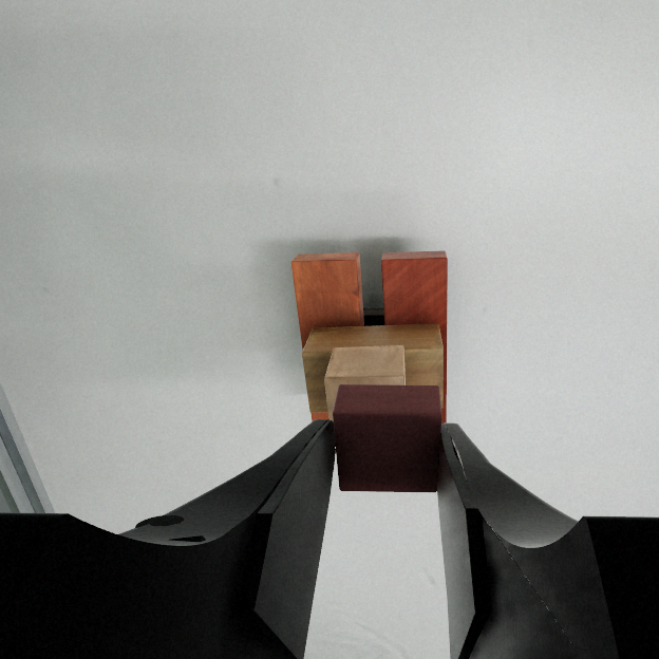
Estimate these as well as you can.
How far is the orange brown wood block at (319, 301) laterally from where the fingertips are (m)? Roughly is fine. Answer: 0.03 m left
how far in front of the tool tip is the orange brown wood block at (319, 301), along the approach
I need it in m. Roughly is fine. Answer: about 0.09 m
